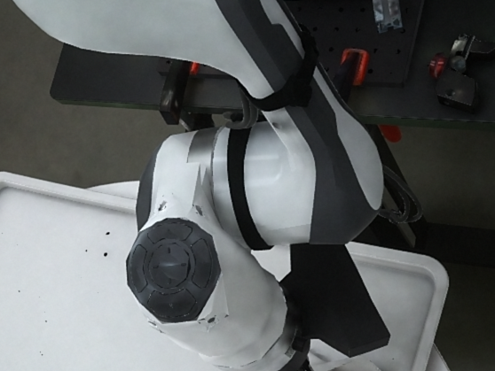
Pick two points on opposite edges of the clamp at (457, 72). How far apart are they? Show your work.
Actual size: about 7.8 cm
Edges: (443, 105), (474, 37)
Apparent size = sqrt((474 - 443)^2 + (105 - 37)^2) = 75 px
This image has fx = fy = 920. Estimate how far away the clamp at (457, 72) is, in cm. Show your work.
Distance = focal length * actual size / apparent size = 920 * 7.8 / 75 = 95.7 cm
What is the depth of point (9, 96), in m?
2.298
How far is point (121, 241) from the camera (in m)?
1.181
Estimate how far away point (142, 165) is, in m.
2.079
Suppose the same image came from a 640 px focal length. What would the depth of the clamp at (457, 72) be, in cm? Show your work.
Distance = focal length * actual size / apparent size = 640 * 7.8 / 75 = 66.6 cm
